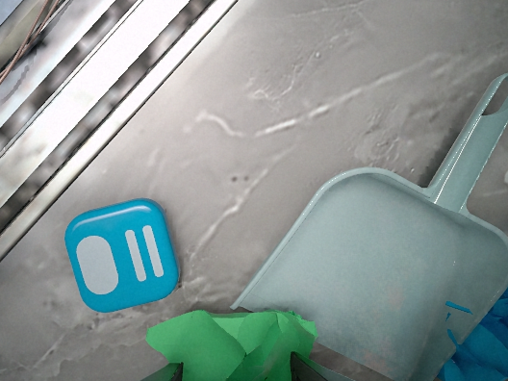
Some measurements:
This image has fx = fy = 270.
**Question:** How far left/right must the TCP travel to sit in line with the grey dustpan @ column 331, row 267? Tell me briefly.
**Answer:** Roughly 2.3 inches right.

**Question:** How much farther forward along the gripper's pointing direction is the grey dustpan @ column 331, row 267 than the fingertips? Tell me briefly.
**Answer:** The grey dustpan @ column 331, row 267: 0.2 inches.

